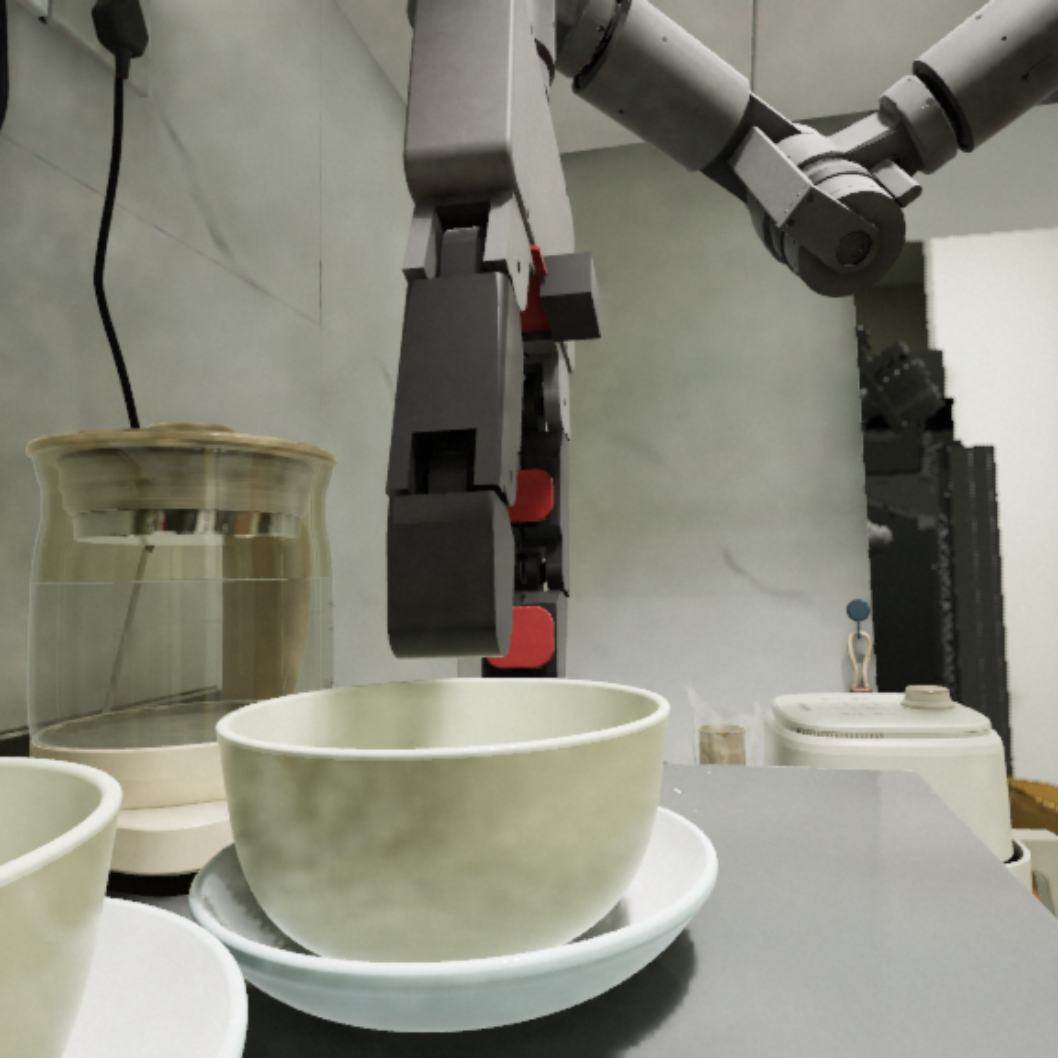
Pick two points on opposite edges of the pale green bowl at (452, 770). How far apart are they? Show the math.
Real size ≈ 12.3 cm
Edges: (231, 831), (657, 809)
Apparent size = √((657 − 231)² + (831 − 809)²) = 427 px
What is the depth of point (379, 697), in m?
0.335
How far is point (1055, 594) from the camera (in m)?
0.992
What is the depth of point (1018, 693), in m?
0.993
